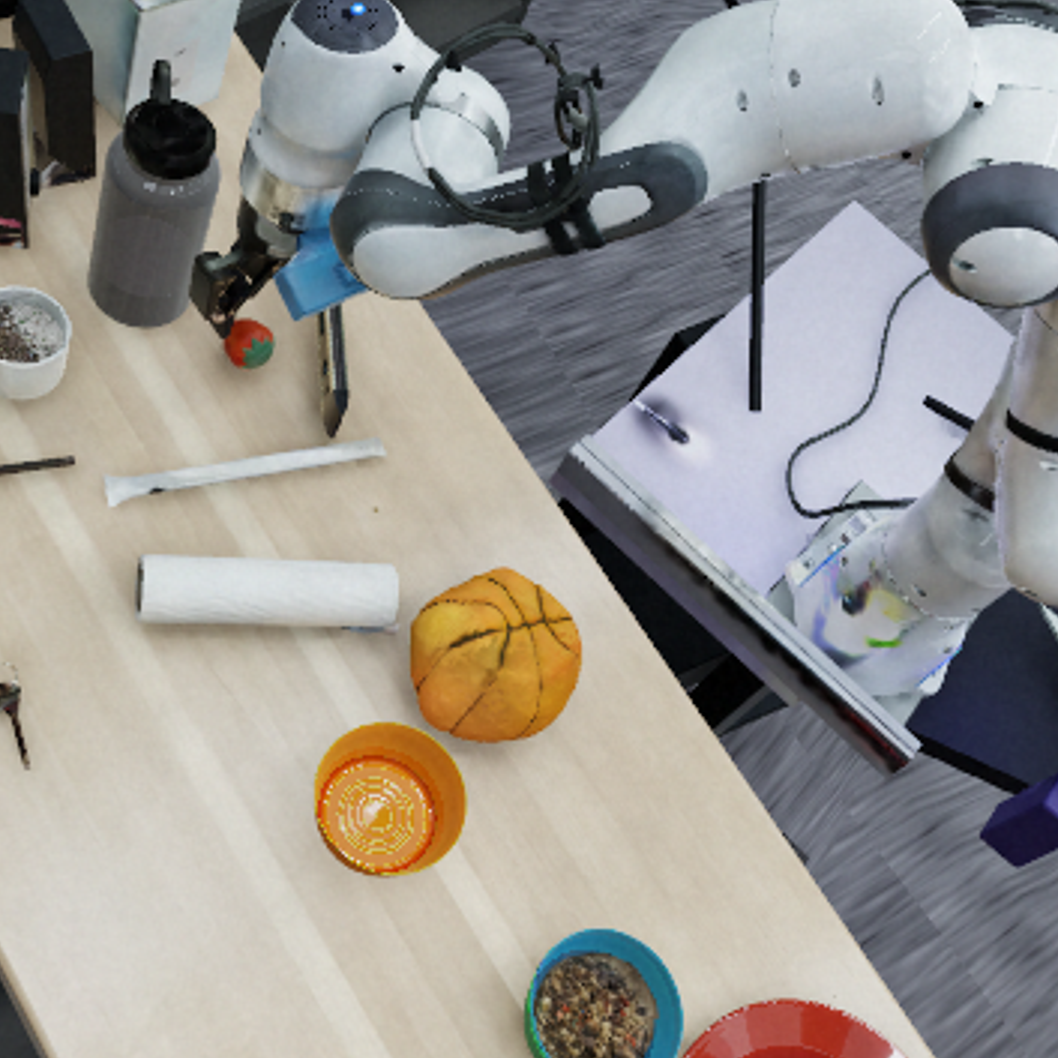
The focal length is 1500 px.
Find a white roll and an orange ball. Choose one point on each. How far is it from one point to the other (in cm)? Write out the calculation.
White roll: pixel (355, 594), depth ≈ 120.6 cm
Orange ball: pixel (511, 639), depth ≈ 116.6 cm
Gap in the image plane ≈ 12.9 cm
Depth gap = 120.6 − 116.6 = 4.0 cm
Total distance = √(gap in the image plane² + depth gap²) = √(12.9² + 4.0²) = 13.5 cm
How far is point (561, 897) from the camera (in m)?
1.192
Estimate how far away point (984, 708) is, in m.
1.513
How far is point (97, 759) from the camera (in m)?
1.128
